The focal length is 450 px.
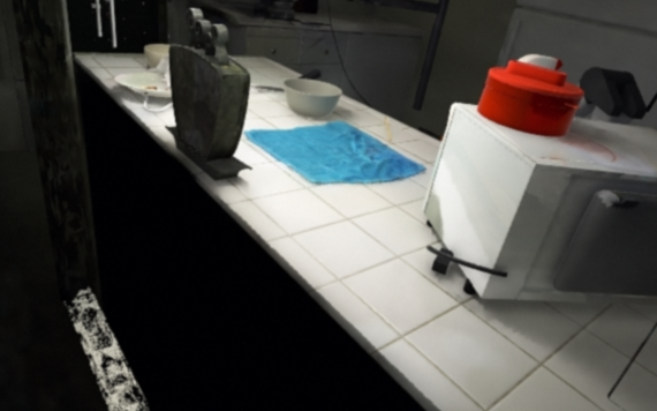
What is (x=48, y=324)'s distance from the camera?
1610mm

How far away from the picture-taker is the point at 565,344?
52.2 centimetres

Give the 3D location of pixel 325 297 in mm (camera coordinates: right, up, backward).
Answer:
(-3, -108, -531)

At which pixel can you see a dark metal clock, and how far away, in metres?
[212, 79], 0.673 metres

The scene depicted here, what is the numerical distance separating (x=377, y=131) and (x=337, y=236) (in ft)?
1.707

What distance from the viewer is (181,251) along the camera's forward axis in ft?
2.917

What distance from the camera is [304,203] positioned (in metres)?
0.724

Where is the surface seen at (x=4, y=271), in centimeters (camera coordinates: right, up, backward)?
(-127.4, -26.0, -180.6)

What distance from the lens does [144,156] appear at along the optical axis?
954 millimetres

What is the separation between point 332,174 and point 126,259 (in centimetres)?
73.8

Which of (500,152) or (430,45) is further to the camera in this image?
(430,45)

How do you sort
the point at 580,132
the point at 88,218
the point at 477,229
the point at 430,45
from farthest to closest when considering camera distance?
the point at 430,45, the point at 88,218, the point at 580,132, the point at 477,229

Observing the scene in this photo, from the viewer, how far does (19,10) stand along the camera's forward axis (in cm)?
123.7

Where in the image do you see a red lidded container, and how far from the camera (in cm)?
(549, 110), 54.4 cm

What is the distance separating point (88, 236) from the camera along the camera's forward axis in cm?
165.4

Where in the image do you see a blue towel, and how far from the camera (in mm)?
(311, 147), 930 mm

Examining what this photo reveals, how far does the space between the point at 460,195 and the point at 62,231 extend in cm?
144.2

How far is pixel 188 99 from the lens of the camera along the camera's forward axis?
0.748 metres

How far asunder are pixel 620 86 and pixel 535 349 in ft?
2.376

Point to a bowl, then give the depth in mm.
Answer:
(301, 94), 1059 mm

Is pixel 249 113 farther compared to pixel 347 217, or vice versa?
pixel 249 113
